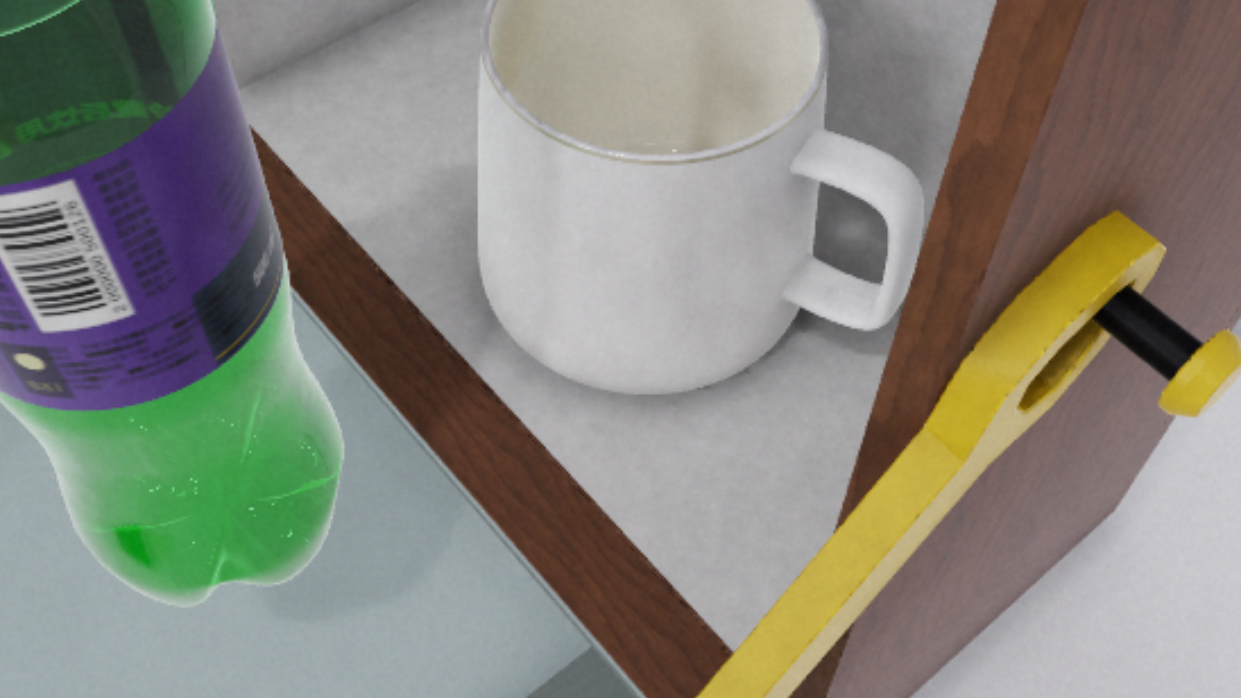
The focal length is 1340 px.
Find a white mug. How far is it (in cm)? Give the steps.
Location: (705, 214)
Edge pixels: (477, 158), (896, 158)
Span in the image = 896 - 477 = 419 px
True span ≈ 10.0 cm
Depth = focal length · true span / span in the image = 1340 · 10.0 / 419 = 32.0 cm
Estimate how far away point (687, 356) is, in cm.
34.7
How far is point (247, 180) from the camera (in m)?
0.235
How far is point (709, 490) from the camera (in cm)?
34.7
